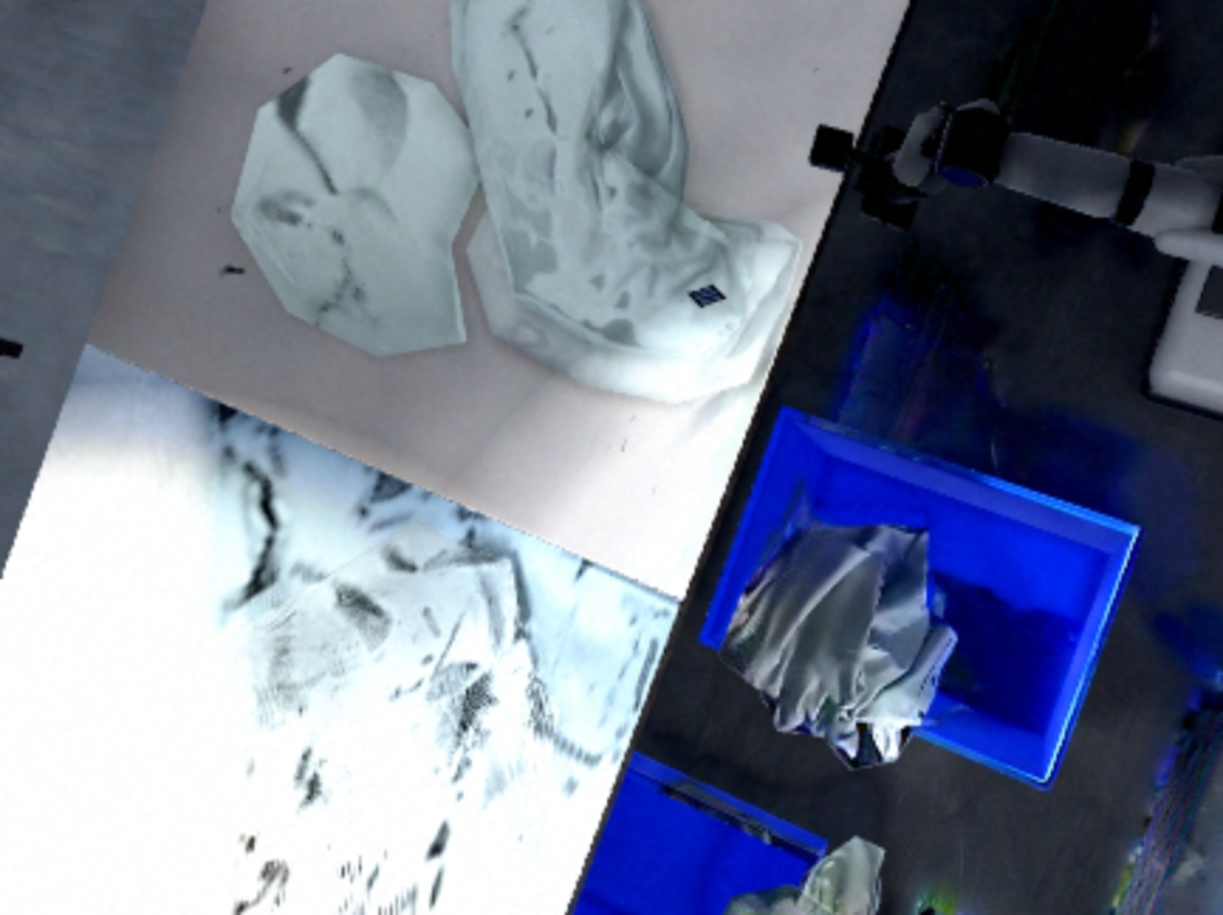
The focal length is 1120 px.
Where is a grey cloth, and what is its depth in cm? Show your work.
Position in the image: (857, 684)
Endpoints: (749, 579), (942, 676)
Span in the image = √((942 - 749)² + (676 - 579)²) = 216 px
Real span ≈ 37.6 cm
Depth = focal length × real span / span in the image = 1120 × 37.6 / 216 = 195.0 cm
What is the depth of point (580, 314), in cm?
150.9
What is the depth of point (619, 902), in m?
2.31
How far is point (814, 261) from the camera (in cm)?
153.8
